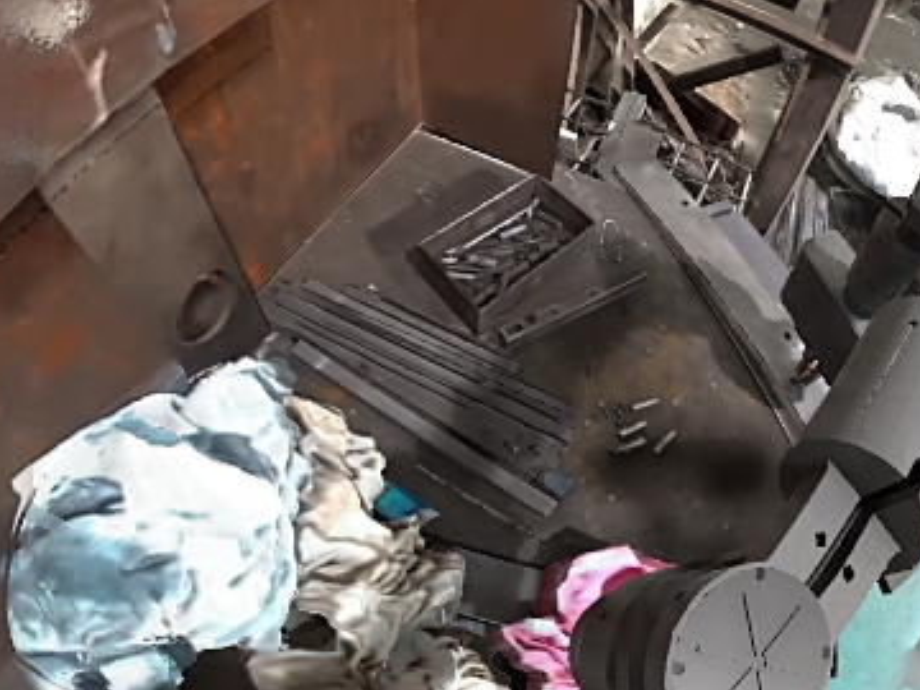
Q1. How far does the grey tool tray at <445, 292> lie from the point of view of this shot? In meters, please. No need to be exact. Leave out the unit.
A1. 0.56

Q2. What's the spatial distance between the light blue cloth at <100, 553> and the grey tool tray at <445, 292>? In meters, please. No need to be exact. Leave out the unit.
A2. 0.40

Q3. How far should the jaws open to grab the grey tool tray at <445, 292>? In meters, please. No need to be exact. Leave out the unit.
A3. 0.11

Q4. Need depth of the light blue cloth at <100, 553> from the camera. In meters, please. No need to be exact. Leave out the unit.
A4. 0.39

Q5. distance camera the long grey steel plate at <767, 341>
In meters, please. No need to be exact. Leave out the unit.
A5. 0.50

